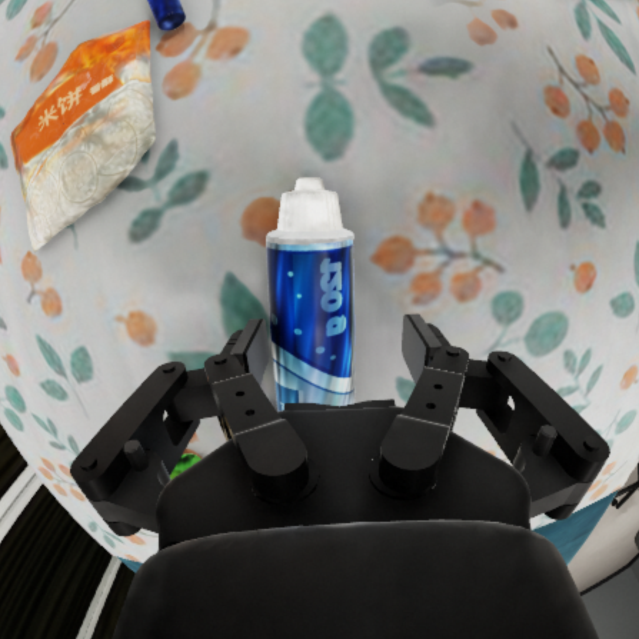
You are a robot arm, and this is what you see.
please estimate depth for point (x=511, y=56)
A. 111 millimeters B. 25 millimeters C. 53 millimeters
A. 111 millimeters
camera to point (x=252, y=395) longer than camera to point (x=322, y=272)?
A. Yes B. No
B. No
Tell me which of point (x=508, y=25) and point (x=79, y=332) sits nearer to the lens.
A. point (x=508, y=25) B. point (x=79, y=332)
A. point (x=508, y=25)
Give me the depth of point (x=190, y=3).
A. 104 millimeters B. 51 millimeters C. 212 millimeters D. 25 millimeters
A. 104 millimeters
